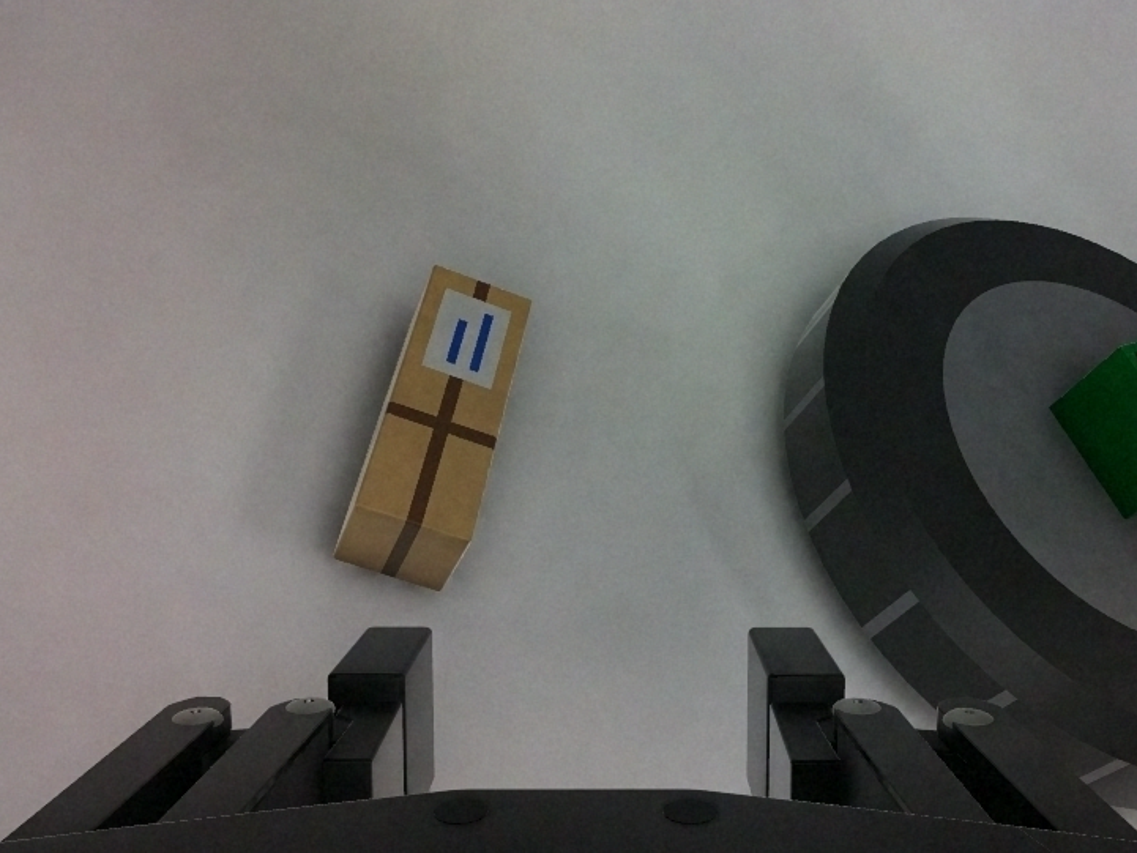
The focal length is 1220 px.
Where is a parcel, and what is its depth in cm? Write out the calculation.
Pixel: (481, 339)
Edges: (392, 576), (490, 284)
Apparent size = sqrt((490 - 392)**2 + (576 - 284)**2) = 308 px
True size ~ 6.7 cm
Depth = focal length * true size / apparent size = 1220 * 6.7 / 308 = 26.5 cm
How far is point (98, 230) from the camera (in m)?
0.266
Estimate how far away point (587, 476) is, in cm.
27.8
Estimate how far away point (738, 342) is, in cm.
32.0
